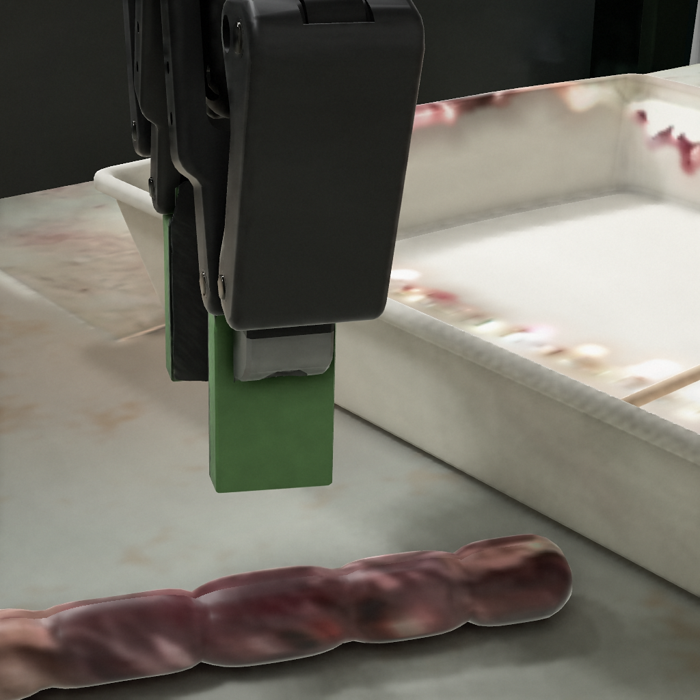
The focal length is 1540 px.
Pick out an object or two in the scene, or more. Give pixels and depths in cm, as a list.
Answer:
- meat skewer (415,597): 34.5 cm

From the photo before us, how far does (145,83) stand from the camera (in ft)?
1.010

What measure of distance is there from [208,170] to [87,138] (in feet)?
5.977

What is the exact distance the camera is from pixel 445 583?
34.7 cm

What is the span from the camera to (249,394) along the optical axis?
0.292 meters

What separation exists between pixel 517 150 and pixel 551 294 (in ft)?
0.349

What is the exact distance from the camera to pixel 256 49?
0.735 feet

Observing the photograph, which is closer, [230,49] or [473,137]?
[230,49]

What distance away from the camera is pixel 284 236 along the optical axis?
24.7 cm

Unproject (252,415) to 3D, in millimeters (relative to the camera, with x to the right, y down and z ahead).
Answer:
(-19, 12, 293)

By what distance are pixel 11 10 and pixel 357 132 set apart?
5.839 ft

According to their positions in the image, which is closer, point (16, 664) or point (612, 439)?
point (16, 664)

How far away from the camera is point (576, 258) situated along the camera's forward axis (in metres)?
0.585

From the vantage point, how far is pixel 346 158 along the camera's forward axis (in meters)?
0.240

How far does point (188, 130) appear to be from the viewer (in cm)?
27.0

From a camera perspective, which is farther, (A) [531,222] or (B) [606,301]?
(A) [531,222]

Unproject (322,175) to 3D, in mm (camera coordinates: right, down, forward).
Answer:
(-4, -27, 241)

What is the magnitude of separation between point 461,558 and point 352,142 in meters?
0.145
